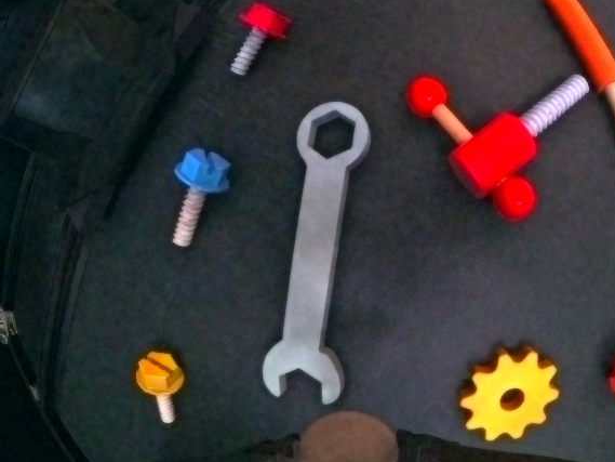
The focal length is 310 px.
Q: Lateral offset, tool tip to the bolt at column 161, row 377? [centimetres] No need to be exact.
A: left by 11 centimetres
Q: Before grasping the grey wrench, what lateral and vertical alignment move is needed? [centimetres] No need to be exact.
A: left by 2 centimetres, then up by 7 centimetres
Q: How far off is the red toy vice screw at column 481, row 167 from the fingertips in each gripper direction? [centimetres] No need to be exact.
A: right by 6 centimetres, then up by 11 centimetres, then forward by 2 centimetres
